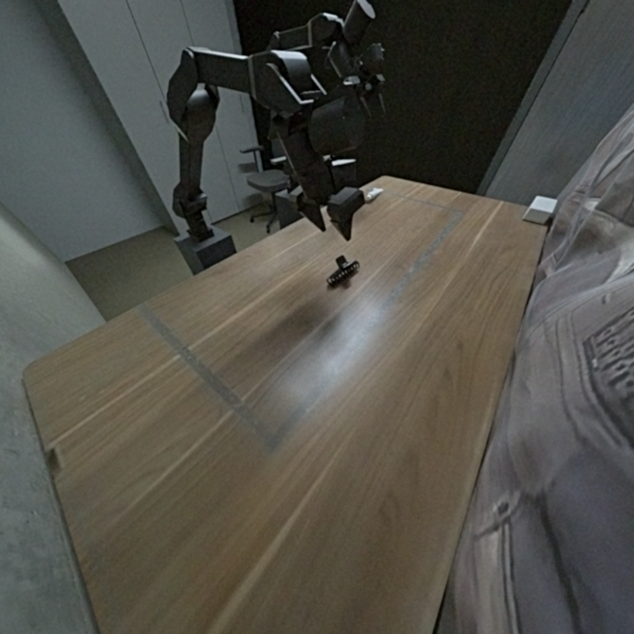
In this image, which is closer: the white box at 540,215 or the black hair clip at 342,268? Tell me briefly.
the black hair clip
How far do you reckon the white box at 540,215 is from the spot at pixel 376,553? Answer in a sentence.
My estimate is 108.1cm.
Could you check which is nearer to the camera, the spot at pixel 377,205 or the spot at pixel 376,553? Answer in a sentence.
The spot at pixel 376,553 is nearer the lens.
